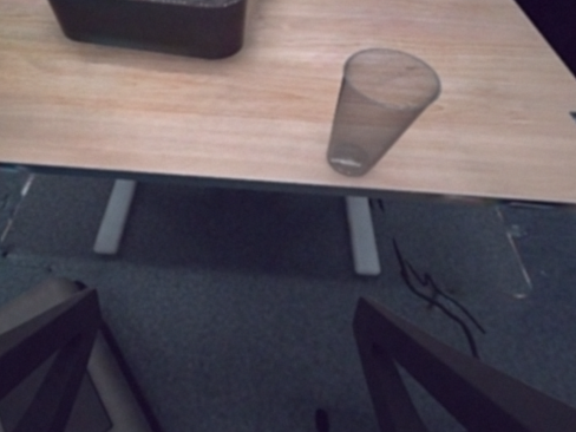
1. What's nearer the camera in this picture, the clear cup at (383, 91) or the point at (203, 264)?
The clear cup at (383, 91).
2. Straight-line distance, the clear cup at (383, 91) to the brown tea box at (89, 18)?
13.5 inches.
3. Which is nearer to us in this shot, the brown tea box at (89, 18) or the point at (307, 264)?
The brown tea box at (89, 18).
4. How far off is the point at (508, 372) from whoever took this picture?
35.5 inches.
